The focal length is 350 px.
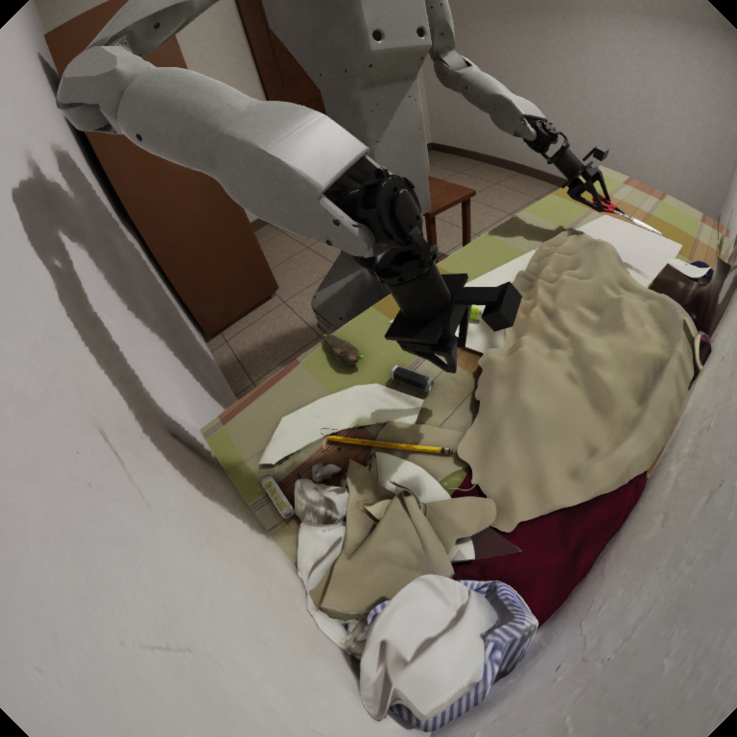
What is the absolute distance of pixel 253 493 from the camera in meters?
0.460

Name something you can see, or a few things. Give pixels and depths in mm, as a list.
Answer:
- blue striped cloth (506, 651): 211 mm
- maroon cloth (560, 558): 317 mm
- large beige fabric (562, 365): 445 mm
- flat beige fabric scrap (428, 437): 466 mm
- crumpled cloth (420, 662): 202 mm
- crumpled beige fabric scrap (376, 526): 376 mm

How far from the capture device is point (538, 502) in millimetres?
362

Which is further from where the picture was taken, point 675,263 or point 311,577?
point 675,263

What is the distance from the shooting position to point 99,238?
0.657m

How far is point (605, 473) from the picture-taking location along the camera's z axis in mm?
352

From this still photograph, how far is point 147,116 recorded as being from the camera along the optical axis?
22.7 centimetres

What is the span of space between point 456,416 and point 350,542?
22.8 cm

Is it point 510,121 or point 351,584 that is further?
point 510,121

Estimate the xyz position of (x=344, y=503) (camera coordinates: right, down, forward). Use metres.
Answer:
(-0.030, 0.163, 0.394)

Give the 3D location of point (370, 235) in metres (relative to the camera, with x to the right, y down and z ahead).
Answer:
(0.002, -0.113, 0.278)

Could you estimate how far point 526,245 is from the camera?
2.279 ft

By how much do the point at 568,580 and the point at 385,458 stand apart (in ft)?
0.943

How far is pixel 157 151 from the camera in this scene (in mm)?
263

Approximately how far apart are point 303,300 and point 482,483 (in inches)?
65.35

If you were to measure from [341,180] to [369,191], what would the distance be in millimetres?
77

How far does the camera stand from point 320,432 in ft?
1.647

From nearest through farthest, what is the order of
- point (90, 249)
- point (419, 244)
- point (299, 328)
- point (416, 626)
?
1. point (416, 626)
2. point (419, 244)
3. point (90, 249)
4. point (299, 328)
